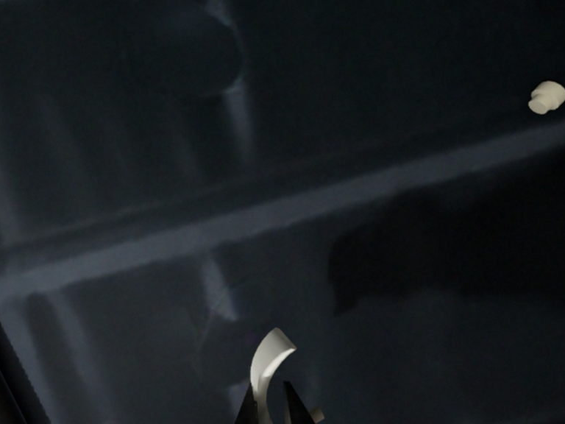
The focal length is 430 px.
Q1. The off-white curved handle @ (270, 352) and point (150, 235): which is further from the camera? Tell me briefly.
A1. The farther one is point (150, 235).

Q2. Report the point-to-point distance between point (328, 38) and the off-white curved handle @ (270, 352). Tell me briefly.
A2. It's about 139 mm.

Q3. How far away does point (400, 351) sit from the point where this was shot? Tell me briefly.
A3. It's 196 mm away.

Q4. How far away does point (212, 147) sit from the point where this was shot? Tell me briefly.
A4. About 188 mm from the camera.

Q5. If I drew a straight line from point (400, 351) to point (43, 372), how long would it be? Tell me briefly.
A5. roughly 159 mm

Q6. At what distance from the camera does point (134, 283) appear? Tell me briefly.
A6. About 185 mm.

